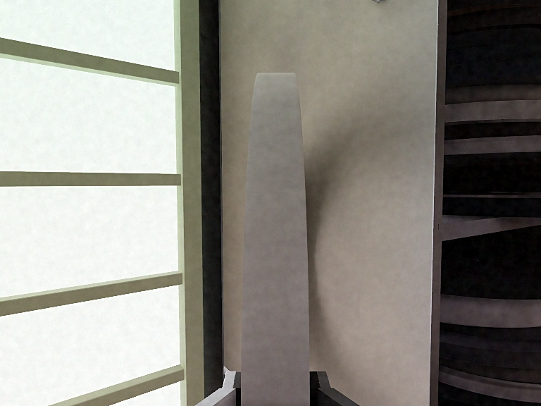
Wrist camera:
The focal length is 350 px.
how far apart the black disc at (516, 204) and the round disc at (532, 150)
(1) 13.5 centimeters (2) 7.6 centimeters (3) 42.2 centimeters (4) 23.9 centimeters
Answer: 2
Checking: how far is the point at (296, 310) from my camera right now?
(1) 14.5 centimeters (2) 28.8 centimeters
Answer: 1
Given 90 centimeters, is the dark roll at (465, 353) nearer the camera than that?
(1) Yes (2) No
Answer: 1
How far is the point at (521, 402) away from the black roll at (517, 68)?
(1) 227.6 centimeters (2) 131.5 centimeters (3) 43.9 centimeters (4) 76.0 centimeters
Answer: 3
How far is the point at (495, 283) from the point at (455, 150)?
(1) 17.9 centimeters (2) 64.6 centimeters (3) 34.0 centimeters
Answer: 1
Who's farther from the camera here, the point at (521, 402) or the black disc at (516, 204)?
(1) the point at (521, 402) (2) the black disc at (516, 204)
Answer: 1
